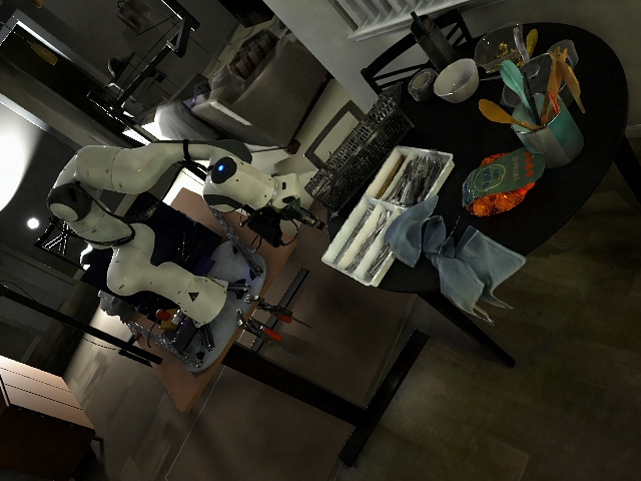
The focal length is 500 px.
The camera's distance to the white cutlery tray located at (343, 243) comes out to 6 ft.
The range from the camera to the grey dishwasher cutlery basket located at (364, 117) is 6 ft.
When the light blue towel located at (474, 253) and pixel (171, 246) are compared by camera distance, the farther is pixel (171, 246).
